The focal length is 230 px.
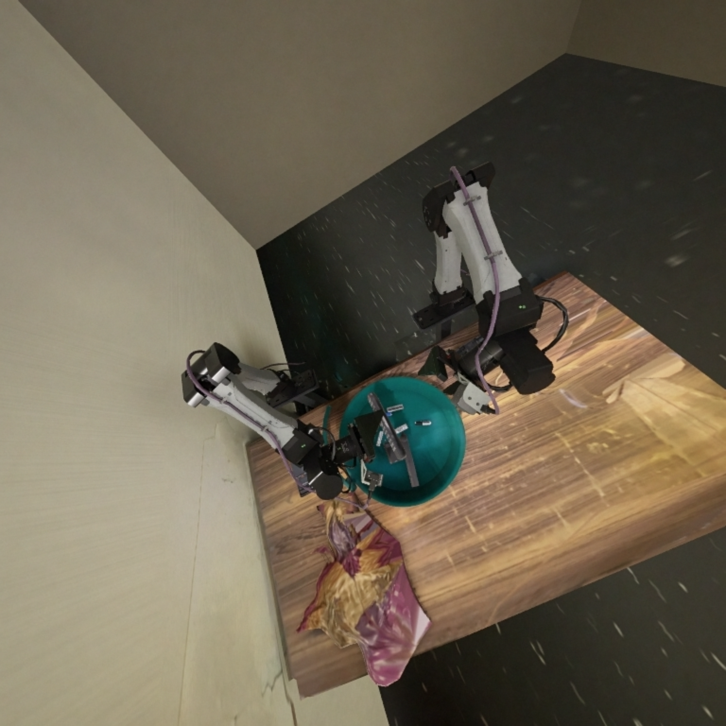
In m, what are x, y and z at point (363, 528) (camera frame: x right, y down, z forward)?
(0.001, 0.445, 0.621)

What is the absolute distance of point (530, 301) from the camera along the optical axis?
354 mm

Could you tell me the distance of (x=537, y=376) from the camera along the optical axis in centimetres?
35.6

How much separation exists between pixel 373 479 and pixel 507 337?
0.399m

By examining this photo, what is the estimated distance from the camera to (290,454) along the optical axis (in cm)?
50.3

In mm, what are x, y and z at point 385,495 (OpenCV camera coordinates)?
(60, 357, 624)

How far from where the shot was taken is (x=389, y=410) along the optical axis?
2.358ft

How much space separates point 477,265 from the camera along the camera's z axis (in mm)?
374

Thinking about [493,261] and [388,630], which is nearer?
[493,261]

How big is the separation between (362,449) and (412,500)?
0.195 m

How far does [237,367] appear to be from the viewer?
516 millimetres

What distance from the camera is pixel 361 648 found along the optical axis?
0.543 metres

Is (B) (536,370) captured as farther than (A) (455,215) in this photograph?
No

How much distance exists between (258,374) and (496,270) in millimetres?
576

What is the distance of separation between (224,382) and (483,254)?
1.632ft

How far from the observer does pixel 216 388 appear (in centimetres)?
42.8

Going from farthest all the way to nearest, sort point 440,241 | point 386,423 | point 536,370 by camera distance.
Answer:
point 386,423
point 440,241
point 536,370
